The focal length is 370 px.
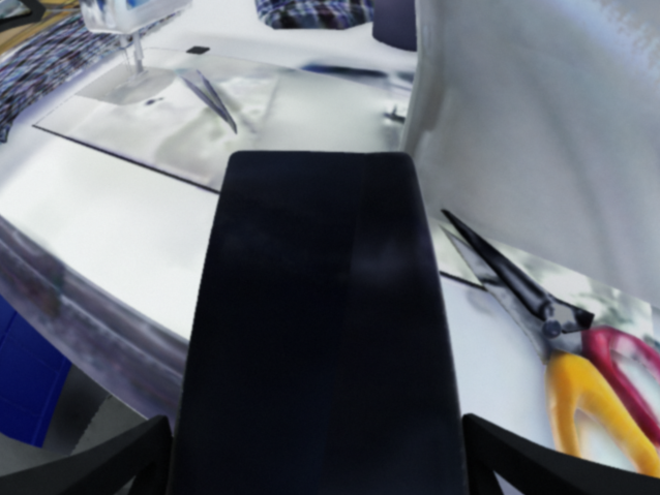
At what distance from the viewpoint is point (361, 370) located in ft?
0.35

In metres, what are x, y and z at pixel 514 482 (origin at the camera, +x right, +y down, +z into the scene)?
(0.042, 0.054, 0.065)

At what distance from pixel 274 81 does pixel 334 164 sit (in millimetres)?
200

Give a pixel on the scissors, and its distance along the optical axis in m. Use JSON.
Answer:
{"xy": [568, 347], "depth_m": 0.163}

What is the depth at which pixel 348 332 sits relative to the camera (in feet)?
0.38

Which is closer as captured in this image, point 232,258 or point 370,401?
point 370,401

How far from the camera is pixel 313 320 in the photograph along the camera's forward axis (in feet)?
0.39

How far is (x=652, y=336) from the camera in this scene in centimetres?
17.3

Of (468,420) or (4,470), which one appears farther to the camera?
(4,470)

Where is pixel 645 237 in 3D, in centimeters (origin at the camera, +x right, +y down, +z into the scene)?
(18.0, -0.4, 15.8)

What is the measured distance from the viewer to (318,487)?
0.09 meters

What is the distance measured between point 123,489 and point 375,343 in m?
0.46

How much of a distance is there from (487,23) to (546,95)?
42mm

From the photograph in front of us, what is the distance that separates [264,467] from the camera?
8.9 cm

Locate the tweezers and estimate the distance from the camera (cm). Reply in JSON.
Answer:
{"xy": [219, 109], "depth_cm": 27.0}

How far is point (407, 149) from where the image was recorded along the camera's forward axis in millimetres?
201

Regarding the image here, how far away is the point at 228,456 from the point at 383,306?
6.8 cm

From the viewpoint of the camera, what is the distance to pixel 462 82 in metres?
0.15

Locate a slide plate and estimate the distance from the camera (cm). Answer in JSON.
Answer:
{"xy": [101, 88], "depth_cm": 31.2}

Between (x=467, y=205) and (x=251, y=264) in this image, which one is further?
(x=467, y=205)
